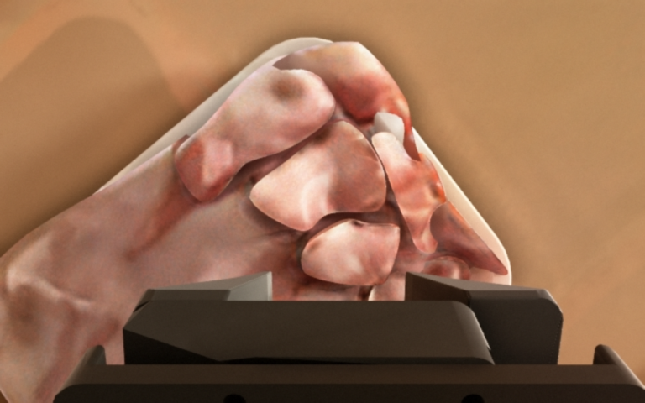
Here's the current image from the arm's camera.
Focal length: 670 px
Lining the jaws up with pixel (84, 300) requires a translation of 10 cm left and 3 cm down.
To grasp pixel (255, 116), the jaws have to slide left.
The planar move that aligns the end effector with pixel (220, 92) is 5 cm left and 5 cm up.
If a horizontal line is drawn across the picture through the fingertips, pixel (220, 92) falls above it.
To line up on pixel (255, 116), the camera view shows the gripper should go up.
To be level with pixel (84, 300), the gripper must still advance 4 cm.
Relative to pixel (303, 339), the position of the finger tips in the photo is higher.
